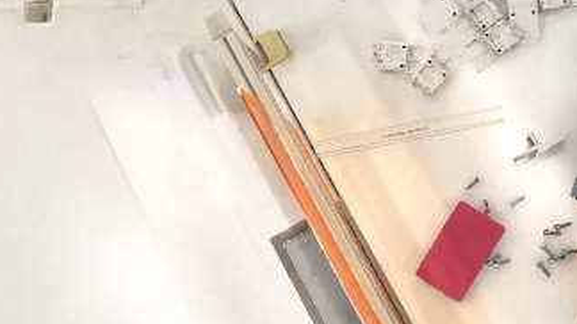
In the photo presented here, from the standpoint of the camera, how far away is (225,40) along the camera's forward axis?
1040 millimetres

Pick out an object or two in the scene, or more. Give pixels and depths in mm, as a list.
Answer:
- light grey bracket (435, 73): 1147 mm

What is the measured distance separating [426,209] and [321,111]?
0.770 feet

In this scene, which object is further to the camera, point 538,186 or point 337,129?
point 337,129

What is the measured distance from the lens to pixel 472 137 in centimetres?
113.4

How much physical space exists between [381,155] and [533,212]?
25.3cm

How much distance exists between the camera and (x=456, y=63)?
1.151 meters

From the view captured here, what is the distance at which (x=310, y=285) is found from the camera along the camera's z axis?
116.2 centimetres

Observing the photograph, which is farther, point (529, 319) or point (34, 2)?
point (34, 2)

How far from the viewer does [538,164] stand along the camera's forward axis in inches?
43.58

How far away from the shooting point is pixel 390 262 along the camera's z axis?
1.140 meters

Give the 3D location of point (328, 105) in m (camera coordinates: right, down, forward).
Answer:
(0.067, -0.093, 1.193)

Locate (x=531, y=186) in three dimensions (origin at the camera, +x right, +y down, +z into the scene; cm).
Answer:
(37.9, 3.8, 110.6)

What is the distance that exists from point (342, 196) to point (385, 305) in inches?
9.83

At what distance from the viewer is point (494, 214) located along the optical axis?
111.3 cm

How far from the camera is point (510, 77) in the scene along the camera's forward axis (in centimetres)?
113.2

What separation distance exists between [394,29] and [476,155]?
249 mm
